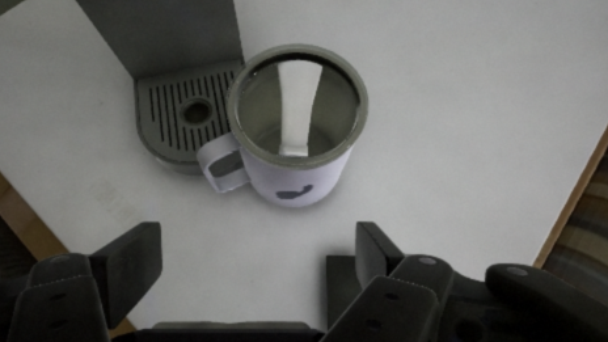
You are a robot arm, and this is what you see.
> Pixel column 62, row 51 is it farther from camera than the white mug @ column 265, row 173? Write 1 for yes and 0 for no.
1
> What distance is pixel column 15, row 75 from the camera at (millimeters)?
Depth: 310 mm.
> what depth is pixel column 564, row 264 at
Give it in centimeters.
I'd say 33.0 cm.
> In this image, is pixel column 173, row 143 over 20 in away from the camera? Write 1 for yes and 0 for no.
0
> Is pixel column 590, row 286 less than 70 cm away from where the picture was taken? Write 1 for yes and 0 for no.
1
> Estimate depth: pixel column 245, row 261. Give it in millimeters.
Pixel column 245, row 261 sits about 257 mm away.
